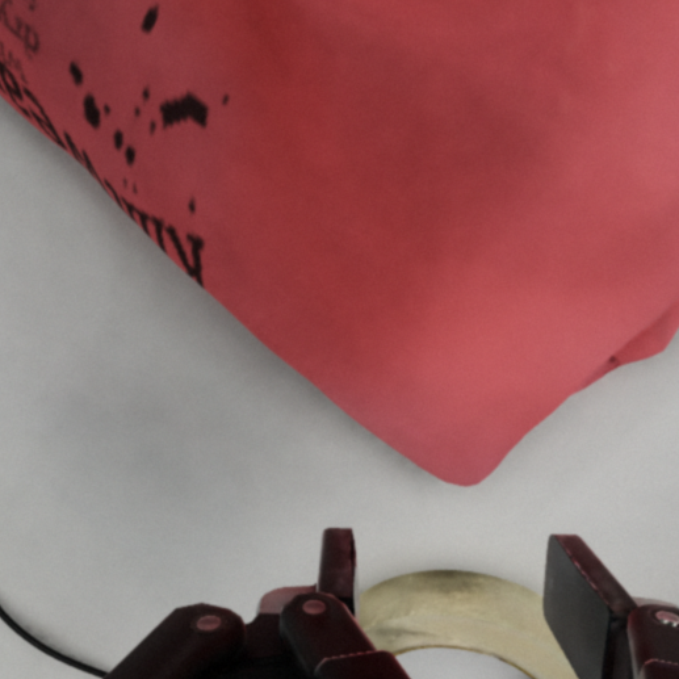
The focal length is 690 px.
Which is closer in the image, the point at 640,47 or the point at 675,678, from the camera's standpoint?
the point at 675,678

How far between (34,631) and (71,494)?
0.395ft

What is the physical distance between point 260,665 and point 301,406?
0.153 m

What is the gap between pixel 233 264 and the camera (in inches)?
7.72

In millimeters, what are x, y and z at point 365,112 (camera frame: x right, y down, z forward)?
(6, -52, 167)

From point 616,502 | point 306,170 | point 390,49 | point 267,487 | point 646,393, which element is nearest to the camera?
point 390,49

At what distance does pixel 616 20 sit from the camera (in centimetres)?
16.1

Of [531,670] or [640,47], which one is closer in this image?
[640,47]

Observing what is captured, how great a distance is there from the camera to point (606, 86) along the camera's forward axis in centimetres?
16.2

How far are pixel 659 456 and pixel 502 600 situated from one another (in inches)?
3.28

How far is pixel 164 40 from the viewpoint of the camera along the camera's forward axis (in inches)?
6.76

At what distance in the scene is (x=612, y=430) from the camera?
0.240 metres

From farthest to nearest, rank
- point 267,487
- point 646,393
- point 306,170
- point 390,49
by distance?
point 267,487, point 646,393, point 306,170, point 390,49

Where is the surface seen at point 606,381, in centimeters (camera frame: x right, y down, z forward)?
(8.7, 1.4, 23.2)

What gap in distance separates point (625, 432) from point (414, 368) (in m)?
0.085

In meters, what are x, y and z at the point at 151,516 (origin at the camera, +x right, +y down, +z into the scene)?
(-0.086, 0.081, 0.306)

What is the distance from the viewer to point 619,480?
0.249 metres

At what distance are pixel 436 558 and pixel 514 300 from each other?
13.5 centimetres

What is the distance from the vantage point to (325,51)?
6.37 inches

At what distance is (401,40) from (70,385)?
0.194 meters

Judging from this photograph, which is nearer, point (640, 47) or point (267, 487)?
point (640, 47)

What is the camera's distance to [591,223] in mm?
176

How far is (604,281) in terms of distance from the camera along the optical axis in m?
0.190
